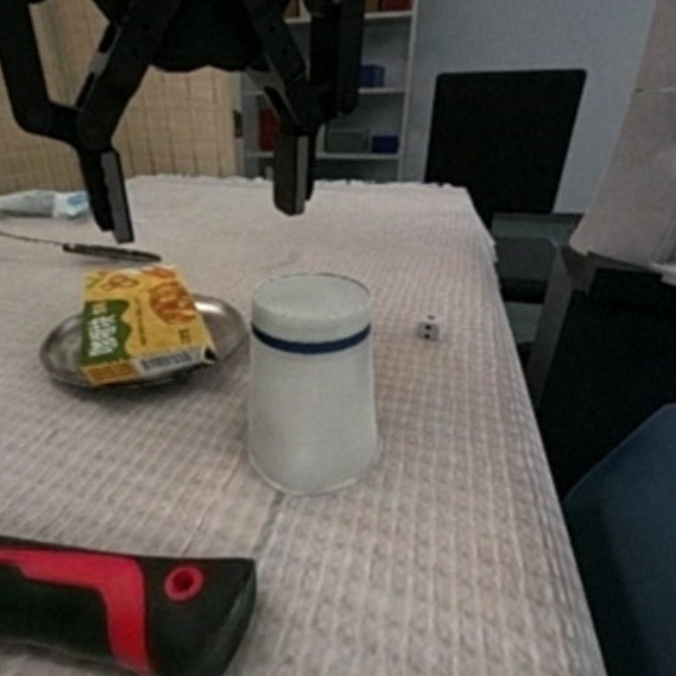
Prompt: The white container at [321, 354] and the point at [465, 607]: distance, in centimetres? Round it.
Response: ~10 centimeters

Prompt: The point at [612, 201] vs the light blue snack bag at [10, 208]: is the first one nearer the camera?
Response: Yes

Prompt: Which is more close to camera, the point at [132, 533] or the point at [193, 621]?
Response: The point at [193, 621]

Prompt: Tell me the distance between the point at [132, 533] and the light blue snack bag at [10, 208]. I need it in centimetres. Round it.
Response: ~66 centimeters

